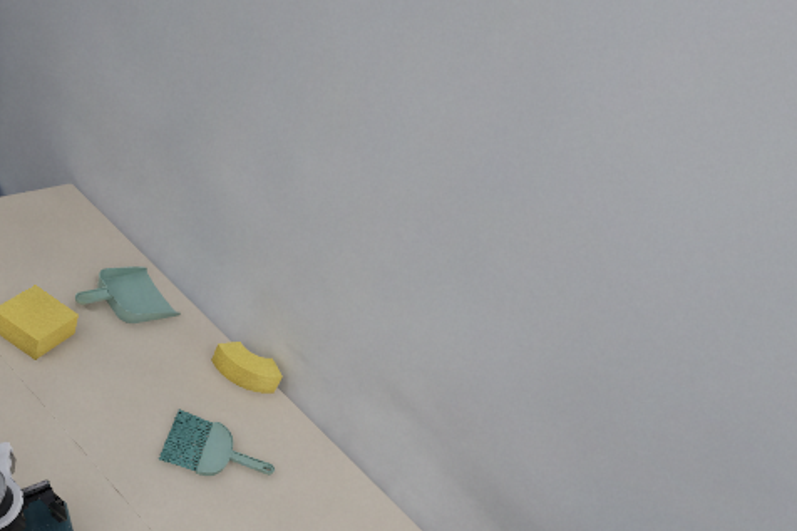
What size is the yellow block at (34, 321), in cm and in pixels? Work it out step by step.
Physical size ≈ 11.5 cm
Edges: (5, 301), (62, 341)
Size in the image = √((62 − 5)² + (341 − 301)²) = 70 px
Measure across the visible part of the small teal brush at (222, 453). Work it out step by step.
Physical size ≈ 19.1 cm
Edges: (169, 433), (272, 472)
Size in the image = √((272 − 169)² + (472 − 433)²) = 110 px
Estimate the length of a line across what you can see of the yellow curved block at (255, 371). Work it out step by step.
Physical size ≈ 13.8 cm
Edges: (214, 351), (278, 383)
Size in the image = √((278 − 214)² + (383 − 351)²) = 72 px
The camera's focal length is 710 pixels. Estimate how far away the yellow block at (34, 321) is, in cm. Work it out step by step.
Depth = focal length × physical size ÷ size in the image = 710 × 11.5 ÷ 70 = 116.6 cm
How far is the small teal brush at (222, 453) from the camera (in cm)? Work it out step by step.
Depth = focal length × physical size ÷ size in the image = 710 × 19.1 ÷ 110 = 123.3 cm
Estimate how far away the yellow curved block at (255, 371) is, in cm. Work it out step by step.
Depth = focal length × physical size ÷ size in the image = 710 × 13.8 ÷ 72 = 136.1 cm
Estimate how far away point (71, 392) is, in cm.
122.0
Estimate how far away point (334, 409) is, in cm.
134.2
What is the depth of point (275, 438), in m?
1.32
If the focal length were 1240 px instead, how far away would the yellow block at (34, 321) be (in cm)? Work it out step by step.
Depth = focal length × physical size ÷ size in the image = 1240 × 11.5 ÷ 70 = 203.7 cm
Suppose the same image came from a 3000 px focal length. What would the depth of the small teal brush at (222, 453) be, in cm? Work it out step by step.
Depth = focal length × physical size ÷ size in the image = 3000 × 19.1 ÷ 110 = 520.9 cm
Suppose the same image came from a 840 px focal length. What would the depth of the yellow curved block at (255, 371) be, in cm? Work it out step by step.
Depth = focal length × physical size ÷ size in the image = 840 × 13.8 ÷ 72 = 161.0 cm
